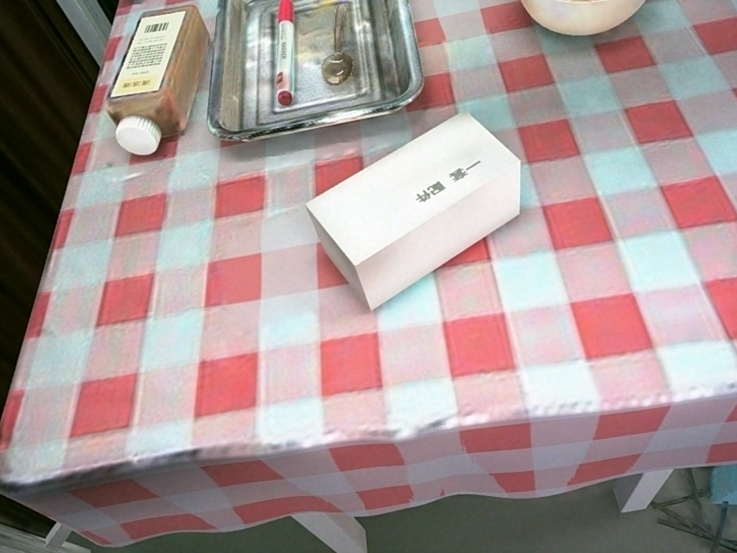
estimated depth of the spoon at <341, 64> (mm) = 556
farther from camera (the white box at <438, 207> vs the spot at pixel <416, 67>) = spot at pixel <416, 67>
depth to the spot at pixel <317, 524> (mm) = 811
